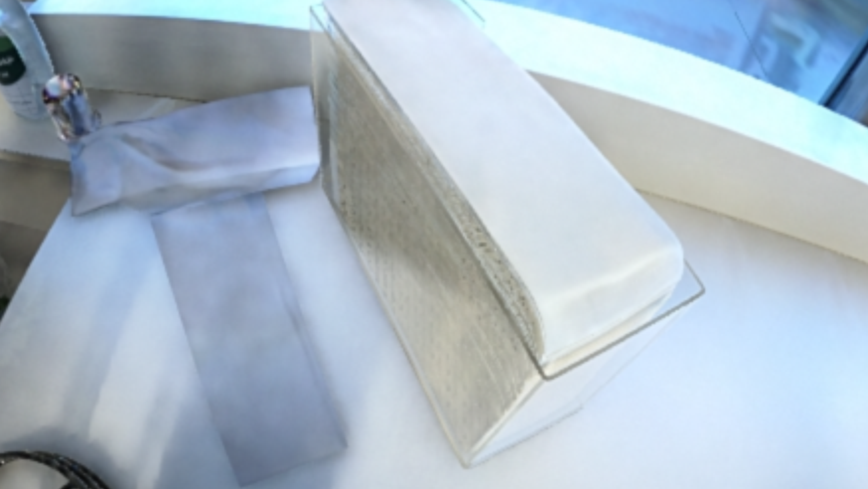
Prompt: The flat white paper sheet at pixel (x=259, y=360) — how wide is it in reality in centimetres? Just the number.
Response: 8.5

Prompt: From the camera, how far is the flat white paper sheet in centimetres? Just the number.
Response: 38.8

